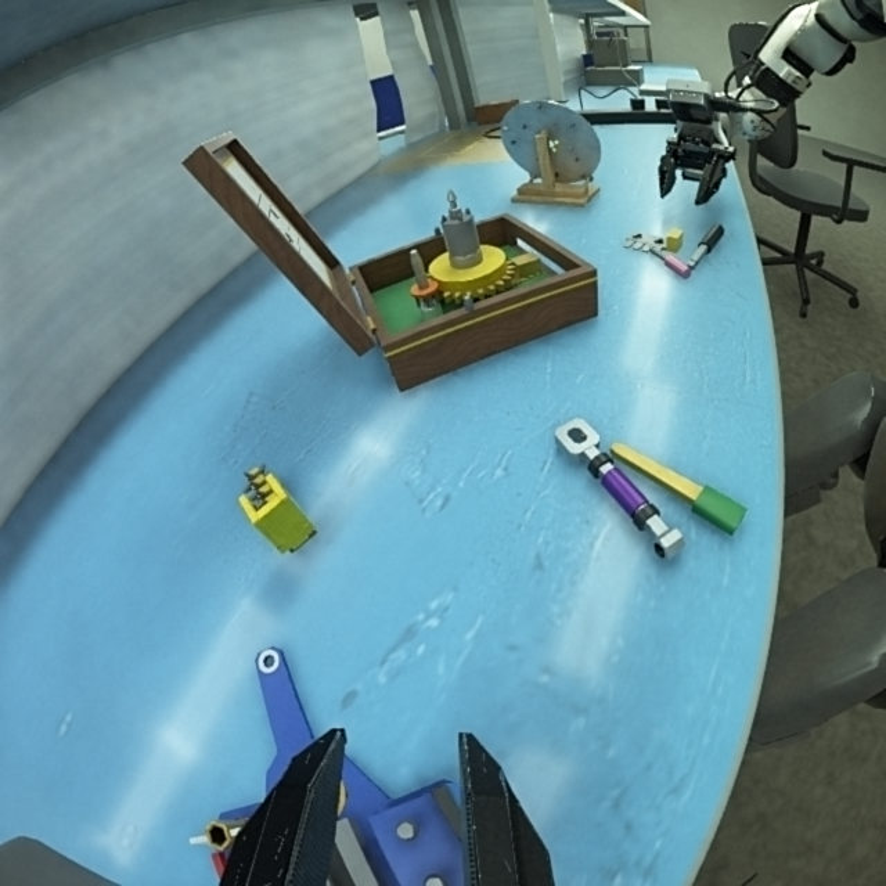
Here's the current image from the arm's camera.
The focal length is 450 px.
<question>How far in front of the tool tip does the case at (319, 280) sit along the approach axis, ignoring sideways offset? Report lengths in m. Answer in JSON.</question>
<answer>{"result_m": 0.173}</answer>
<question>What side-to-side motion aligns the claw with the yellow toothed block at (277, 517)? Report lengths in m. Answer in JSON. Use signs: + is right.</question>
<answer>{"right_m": -0.068}</answer>
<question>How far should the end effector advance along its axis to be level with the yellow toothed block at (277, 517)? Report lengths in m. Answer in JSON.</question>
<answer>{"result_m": 0.108}</answer>
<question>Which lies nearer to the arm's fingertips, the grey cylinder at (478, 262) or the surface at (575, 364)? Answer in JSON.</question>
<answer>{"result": "surface at (575, 364)"}</answer>
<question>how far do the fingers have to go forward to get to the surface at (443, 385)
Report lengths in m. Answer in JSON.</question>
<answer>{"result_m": 0.231}</answer>
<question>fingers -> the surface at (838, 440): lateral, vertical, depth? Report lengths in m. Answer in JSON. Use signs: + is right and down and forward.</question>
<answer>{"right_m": 0.388, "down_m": -0.024, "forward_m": 0.223}</answer>
